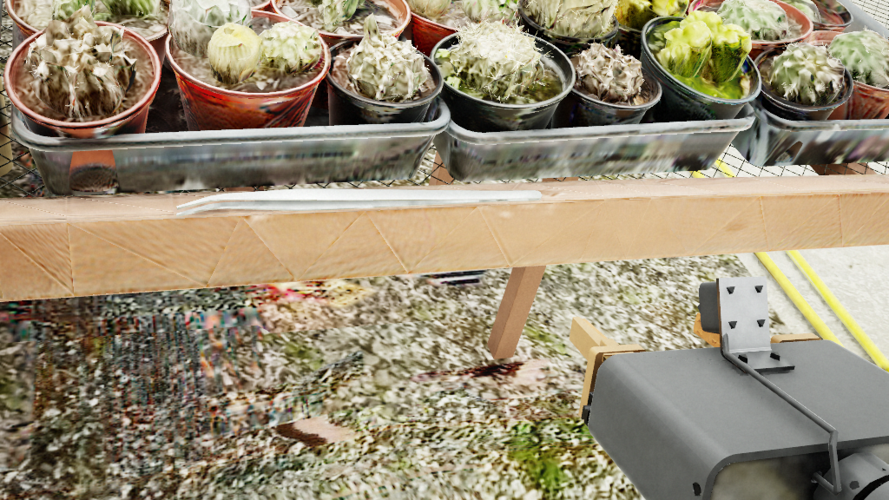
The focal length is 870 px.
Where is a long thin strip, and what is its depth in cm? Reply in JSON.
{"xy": [370, 197], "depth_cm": 56.0}
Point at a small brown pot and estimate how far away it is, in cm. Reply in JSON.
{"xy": [80, 84], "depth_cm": 47.0}
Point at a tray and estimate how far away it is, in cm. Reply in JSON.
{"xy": [496, 161], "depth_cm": 60.1}
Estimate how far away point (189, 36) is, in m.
0.525
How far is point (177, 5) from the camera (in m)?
0.527
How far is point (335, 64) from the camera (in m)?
0.564
